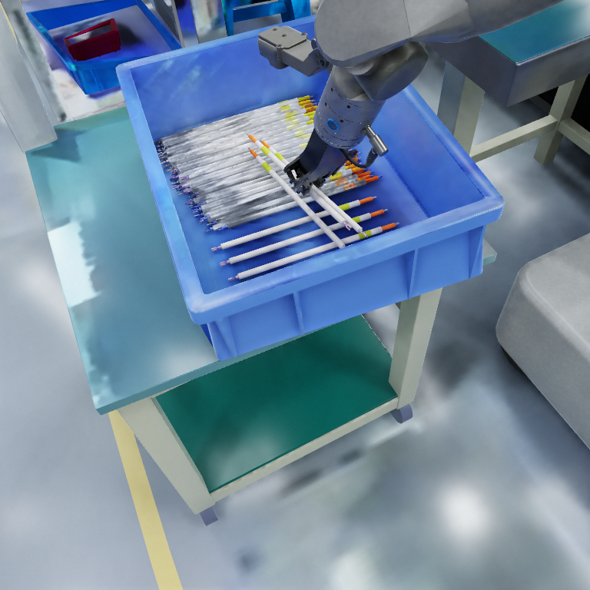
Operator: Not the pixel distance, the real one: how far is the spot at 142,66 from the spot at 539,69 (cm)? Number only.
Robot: 50.3
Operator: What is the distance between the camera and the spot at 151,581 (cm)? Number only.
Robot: 101.8
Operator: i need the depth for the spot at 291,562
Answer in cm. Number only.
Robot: 102.2
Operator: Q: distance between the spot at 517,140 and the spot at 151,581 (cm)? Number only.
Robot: 131.1
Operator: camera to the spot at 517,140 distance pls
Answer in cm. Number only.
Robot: 144.8
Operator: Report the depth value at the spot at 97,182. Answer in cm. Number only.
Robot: 81.5
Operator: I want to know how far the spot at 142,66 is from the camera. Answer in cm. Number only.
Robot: 75.9
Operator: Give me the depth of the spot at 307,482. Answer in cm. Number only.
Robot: 110.5
